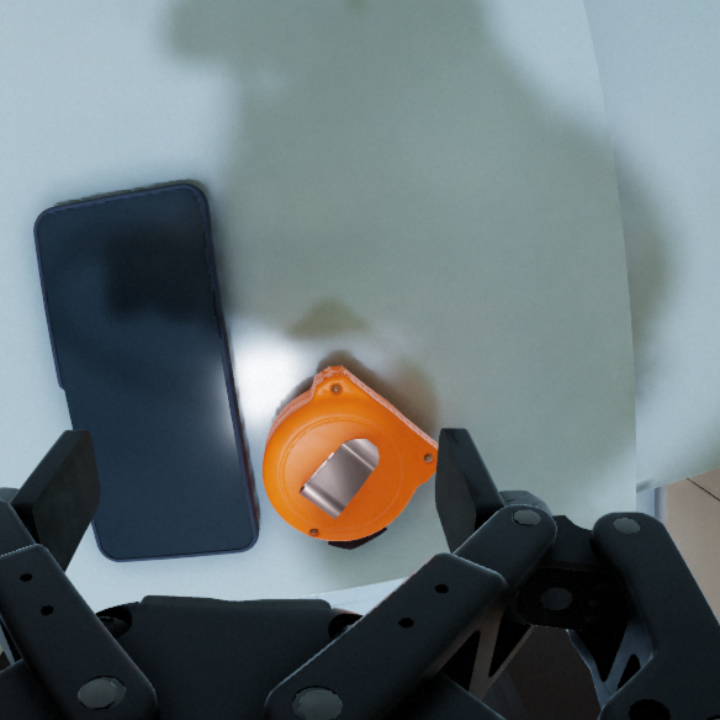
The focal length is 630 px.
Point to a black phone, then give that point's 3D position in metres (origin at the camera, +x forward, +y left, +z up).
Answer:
(130, 285), at (0.255, 0.098, 0.032)

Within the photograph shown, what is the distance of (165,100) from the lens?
25.2cm

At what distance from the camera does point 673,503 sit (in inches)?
46.02

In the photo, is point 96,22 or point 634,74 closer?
point 96,22

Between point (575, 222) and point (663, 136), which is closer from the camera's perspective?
point (575, 222)

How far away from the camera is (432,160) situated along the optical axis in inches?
10.56

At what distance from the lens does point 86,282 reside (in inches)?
9.97

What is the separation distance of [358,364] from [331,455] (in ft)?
0.15

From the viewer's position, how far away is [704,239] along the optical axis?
31.3 cm

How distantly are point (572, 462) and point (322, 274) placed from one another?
0.15 metres

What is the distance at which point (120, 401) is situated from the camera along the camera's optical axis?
0.26 meters

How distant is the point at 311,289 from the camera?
27.5 cm

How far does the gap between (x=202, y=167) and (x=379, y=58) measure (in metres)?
0.09

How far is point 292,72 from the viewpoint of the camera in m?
0.26

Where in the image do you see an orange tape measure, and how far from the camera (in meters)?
(333, 458), 0.257 meters

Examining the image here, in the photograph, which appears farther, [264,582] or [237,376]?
[264,582]

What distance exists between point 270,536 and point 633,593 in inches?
9.04

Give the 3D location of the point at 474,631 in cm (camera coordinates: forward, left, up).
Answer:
(8.4, -1.7, -3.9)

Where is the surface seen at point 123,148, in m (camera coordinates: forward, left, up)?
(0.255, 0.104, 0.093)
